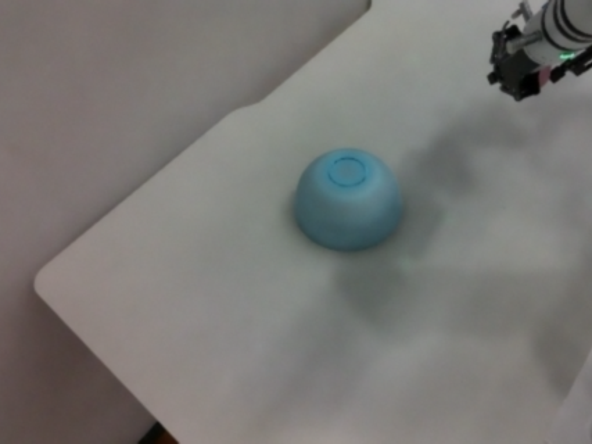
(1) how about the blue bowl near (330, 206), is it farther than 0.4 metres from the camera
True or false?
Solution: true
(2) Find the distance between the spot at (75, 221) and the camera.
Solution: about 0.642 metres
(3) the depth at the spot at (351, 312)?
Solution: about 0.565 metres
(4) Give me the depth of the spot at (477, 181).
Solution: about 0.660 metres
